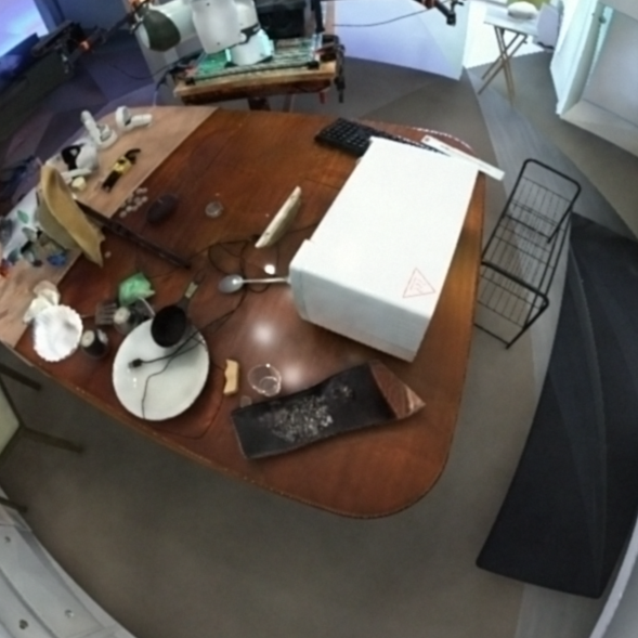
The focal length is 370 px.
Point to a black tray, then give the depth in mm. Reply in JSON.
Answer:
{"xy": [277, 429], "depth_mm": 624}

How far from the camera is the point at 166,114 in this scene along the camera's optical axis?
1143 mm

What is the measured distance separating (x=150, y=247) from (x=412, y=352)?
654 millimetres

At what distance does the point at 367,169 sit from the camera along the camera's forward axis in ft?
2.026

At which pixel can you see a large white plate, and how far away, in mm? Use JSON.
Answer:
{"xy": [170, 400], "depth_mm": 671}

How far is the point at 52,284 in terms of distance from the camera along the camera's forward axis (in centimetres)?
82.3

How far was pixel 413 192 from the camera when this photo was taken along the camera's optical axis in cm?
58.5

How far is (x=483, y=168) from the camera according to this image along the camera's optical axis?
0.859 metres

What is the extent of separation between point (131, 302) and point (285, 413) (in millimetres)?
441

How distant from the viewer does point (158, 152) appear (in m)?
1.032

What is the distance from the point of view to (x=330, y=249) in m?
0.549

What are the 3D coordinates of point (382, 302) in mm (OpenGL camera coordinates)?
(90, 22, -509)

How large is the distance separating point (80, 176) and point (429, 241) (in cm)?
114.2

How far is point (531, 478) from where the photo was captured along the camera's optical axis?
1.201 meters

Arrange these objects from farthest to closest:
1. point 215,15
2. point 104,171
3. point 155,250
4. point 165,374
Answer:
point 104,171 > point 155,250 > point 165,374 > point 215,15

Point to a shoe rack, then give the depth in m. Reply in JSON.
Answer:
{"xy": [513, 278], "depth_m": 1.102}

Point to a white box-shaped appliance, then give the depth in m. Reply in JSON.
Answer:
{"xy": [374, 236], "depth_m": 0.552}

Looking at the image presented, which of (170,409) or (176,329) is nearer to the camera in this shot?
(170,409)

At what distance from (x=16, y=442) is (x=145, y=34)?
4.839ft

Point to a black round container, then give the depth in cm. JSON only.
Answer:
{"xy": [163, 331], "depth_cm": 70.4}

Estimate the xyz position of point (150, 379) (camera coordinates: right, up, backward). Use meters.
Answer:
(-0.346, -0.130, -0.694)

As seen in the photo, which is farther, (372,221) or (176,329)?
(176,329)
